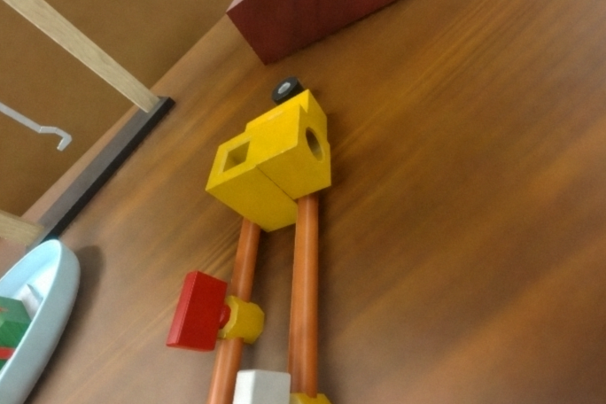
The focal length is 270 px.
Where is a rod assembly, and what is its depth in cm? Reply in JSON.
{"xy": [270, 166], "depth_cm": 9.8}
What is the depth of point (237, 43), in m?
0.352
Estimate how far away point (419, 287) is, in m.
0.085
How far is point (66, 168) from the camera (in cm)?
52.1
